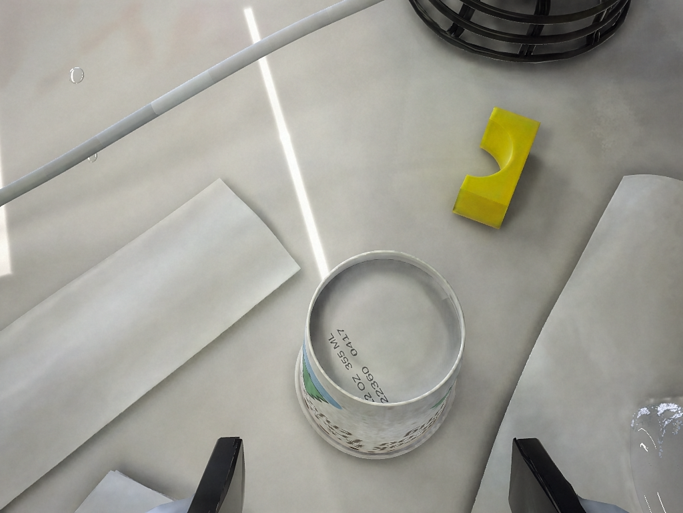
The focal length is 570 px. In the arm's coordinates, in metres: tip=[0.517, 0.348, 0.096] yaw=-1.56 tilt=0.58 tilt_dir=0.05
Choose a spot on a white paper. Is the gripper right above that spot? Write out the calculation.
White paper: at (175, 263)
Spot straight below the gripper: (369, 459)
Gap right in the picture ≈ -0.115 m
Gap up in the picture ≈ 0.111 m
Picture right, in the arm's axes = (cos(yaw), sin(yaw)) = (cos(-1.56), sin(-1.56)) = (0.011, -1.000)
Picture up, in the arm's axes = (-sin(yaw), cos(yaw)) = (1.000, 0.011)
Move = gap right × picture right + gap up × picture up = -0.115 × (0.011, -1.000) + 0.111 × (1.000, 0.011) = (0.110, 0.116) m
Target = tip + move = (0.517, 0.348) + (0.110, 0.116) = (0.627, 0.464) m
Distance to move = √(0.110² + 0.116²) = 0.160 m
Lined up (within 0.02 m)? 0.160 ≥ 0.02, so no
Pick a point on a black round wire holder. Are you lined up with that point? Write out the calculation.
Black round wire holder: at (457, 26)
Spot straight below the gripper: (369, 459)
Gap right in the picture ≈ 0.066 m
Gap up in the picture ≈ 0.277 m
Picture right, in the arm's axes = (cos(yaw), sin(yaw)) = (cos(-1.56), sin(-1.56)) = (0.011, -1.000)
Picture up, in the arm's axes = (-sin(yaw), cos(yaw)) = (1.000, 0.011)
Move = gap right × picture right + gap up × picture up = 0.066 × (0.011, -1.000) + 0.277 × (1.000, 0.011) = (0.278, -0.063) m
Target = tip + move = (0.517, 0.348) + (0.278, -0.063) = (0.795, 0.285) m
Distance to move = √(0.278² + (-0.063)²) = 0.285 m
Lined up (within 0.02 m)? 0.285 ≥ 0.02, so no
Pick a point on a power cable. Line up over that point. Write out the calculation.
Power cable: at (40, 179)
Spot straight below the gripper: (369, 459)
Gap right in the picture ≈ -0.179 m
Gap up in the picture ≈ 0.146 m
Picture right, in the arm's axes = (cos(yaw), sin(yaw)) = (cos(-1.56), sin(-1.56)) = (0.011, -1.000)
Picture up, in the arm's axes = (-sin(yaw), cos(yaw)) = (1.000, 0.011)
Move = gap right × picture right + gap up × picture up = -0.179 × (0.011, -1.000) + 0.146 × (1.000, 0.011) = (0.144, 0.181) m
Target = tip + move = (0.517, 0.348) + (0.144, 0.181) = (0.661, 0.529) m
Distance to move = √(0.144² + 0.181²) = 0.231 m
Lined up before the move (within 0.02 m)? 0.231 ≥ 0.02, so no
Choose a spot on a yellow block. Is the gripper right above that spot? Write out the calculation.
Yellow block: at (507, 136)
Spot straight below the gripper: (369, 459)
Gap right in the picture ≈ 0.086 m
Gap up in the picture ≈ 0.180 m
Picture right, in the arm's axes = (cos(yaw), sin(yaw)) = (cos(-1.56), sin(-1.56)) = (0.011, -1.000)
Picture up, in the arm's axes = (-sin(yaw), cos(yaw)) = (1.000, 0.011)
Move = gap right × picture right + gap up × picture up = 0.086 × (0.011, -1.000) + 0.180 × (1.000, 0.011) = (0.181, -0.084) m
Target = tip + move = (0.517, 0.348) + (0.181, -0.084) = (0.698, 0.264) m
Distance to move = √(0.181² + (-0.084)²) = 0.200 m
Lined up (within 0.02 m)? 0.200 ≥ 0.02, so no
